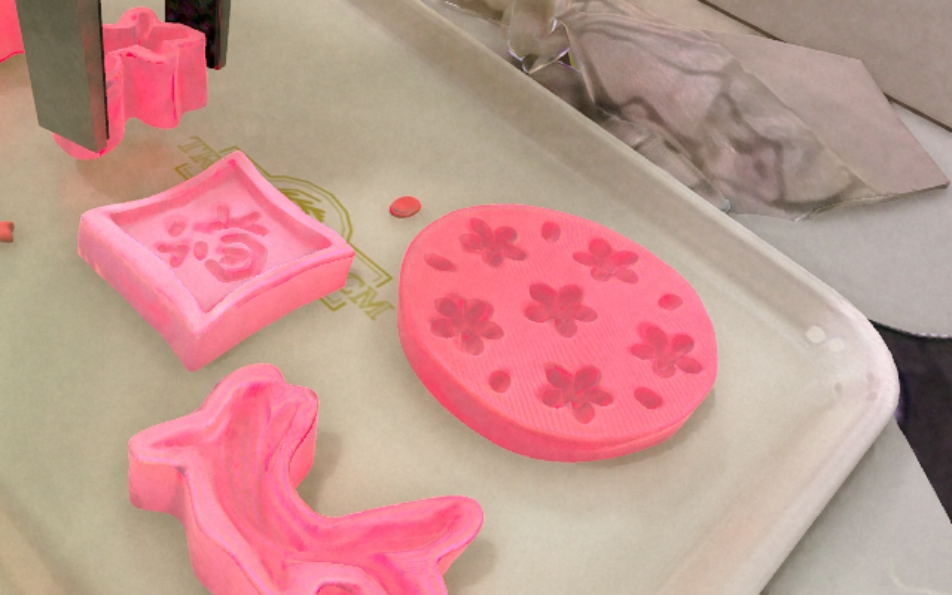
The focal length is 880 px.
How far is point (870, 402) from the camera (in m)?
0.291
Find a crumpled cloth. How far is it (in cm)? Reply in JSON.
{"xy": [792, 158], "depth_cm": 39.1}
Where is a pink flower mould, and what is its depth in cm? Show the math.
Location: (588, 322)
Endpoints: (403, 261), (695, 408)
Apparent size = √((695 − 403)² + (408 − 261)²) = 327 px
Actual size ≈ 10.2 cm
Distance from the camera = focal length × actual size ÷ apparent size = 880 × 10.2 ÷ 327 = 27.4 cm
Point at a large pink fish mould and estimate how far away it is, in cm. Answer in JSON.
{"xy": [223, 448], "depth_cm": 21.3}
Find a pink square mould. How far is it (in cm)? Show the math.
Location: (223, 262)
Endpoints: (126, 299), (294, 203)
Apparent size = √((294 − 126)² + (299 − 203)²) = 193 px
Actual size ≈ 6.0 cm
Distance from the camera = focal length × actual size ÷ apparent size = 880 × 6.0 ÷ 193 = 27.4 cm
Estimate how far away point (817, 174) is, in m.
0.394
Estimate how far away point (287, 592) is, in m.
0.187
